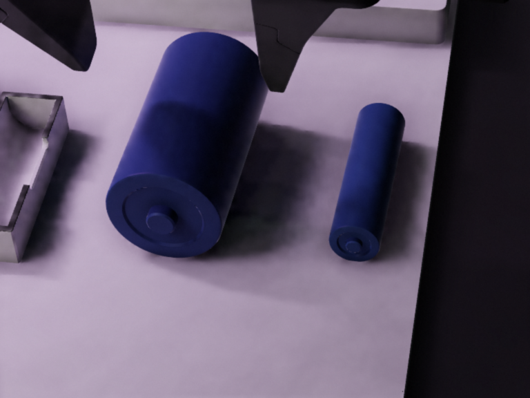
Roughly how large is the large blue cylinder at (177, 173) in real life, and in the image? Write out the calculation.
Real size ≈ 6.6 cm
Endpoints: (151, 252), (223, 34)
Size in pixels = √((223 − 151)² + (252 − 34)²) = 230 px
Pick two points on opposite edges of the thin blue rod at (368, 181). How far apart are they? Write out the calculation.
Real size ≈ 1.4 cm
Endpoints: (343, 176), (392, 187)
Size in pixels = √((392 − 343)² + (187 − 176)²) = 50 px
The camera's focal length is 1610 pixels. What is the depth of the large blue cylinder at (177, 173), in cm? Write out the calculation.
Distance = focal length × real size ÷ size in pixels = 1610 × 6.6 ÷ 230 = 46.2 cm
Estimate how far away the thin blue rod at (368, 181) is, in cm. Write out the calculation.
Distance = focal length × real size ÷ size in pixels = 1610 × 1.4 ÷ 50 = 45.1 cm
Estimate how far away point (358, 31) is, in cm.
50.1
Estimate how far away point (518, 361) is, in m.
0.42
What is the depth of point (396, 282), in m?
0.43
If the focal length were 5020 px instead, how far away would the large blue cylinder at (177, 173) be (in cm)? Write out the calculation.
Distance = focal length × real size ÷ size in pixels = 5020 × 6.6 ÷ 230 = 144.1 cm
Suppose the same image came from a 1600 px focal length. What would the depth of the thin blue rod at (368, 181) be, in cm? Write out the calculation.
Distance = focal length × real size ÷ size in pixels = 1600 × 1.4 ÷ 50 = 44.8 cm
